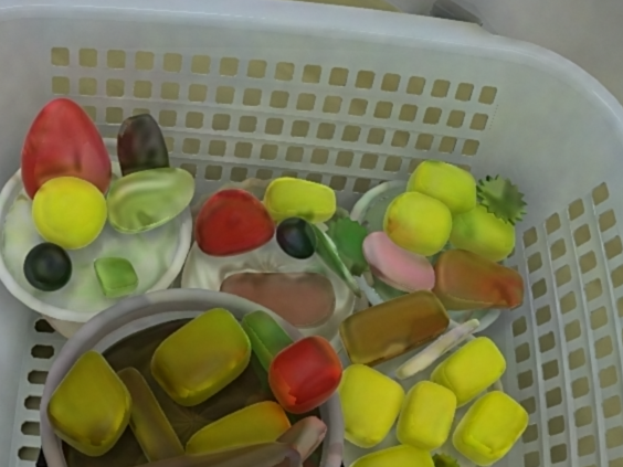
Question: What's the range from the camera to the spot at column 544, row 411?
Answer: 24.4 centimetres.

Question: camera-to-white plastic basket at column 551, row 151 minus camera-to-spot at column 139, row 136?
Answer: Roughly 4.8 centimetres farther from the camera.

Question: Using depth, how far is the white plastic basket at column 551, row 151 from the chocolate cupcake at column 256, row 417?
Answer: The distance is about 17.2 centimetres.

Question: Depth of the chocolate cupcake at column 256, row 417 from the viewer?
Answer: 14.5 centimetres, roughly.

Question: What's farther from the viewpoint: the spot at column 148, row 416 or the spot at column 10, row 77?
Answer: The spot at column 10, row 77 sits farther back.

